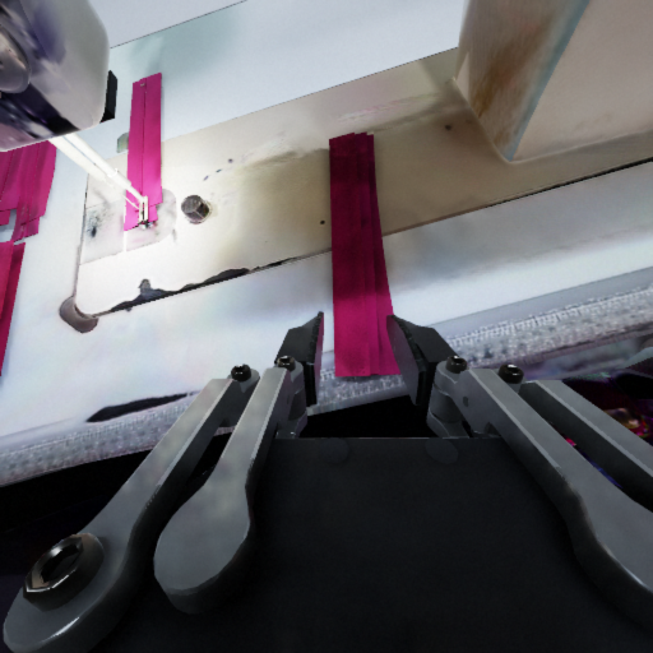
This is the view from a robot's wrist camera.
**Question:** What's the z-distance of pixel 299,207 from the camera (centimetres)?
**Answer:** 19.9 cm

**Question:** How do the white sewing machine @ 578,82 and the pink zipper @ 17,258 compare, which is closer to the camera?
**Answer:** the white sewing machine

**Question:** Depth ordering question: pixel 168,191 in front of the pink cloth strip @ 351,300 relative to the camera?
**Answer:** no

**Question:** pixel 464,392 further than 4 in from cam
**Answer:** no

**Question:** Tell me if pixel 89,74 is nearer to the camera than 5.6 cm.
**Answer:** no

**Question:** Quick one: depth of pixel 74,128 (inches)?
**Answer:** 5.0 in

